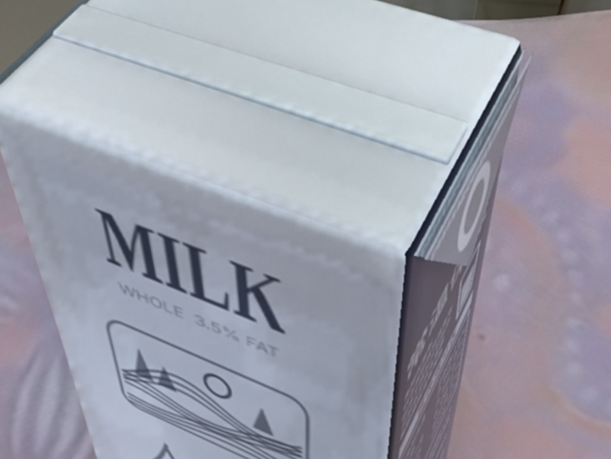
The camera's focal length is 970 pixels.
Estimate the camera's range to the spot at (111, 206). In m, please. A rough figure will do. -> approx. 0.12 meters
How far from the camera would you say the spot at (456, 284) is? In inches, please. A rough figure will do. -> approx. 5 inches
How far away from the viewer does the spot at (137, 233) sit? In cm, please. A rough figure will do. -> approx. 12 centimeters
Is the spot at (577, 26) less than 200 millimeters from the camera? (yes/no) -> no
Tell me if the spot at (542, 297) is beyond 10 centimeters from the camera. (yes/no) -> yes
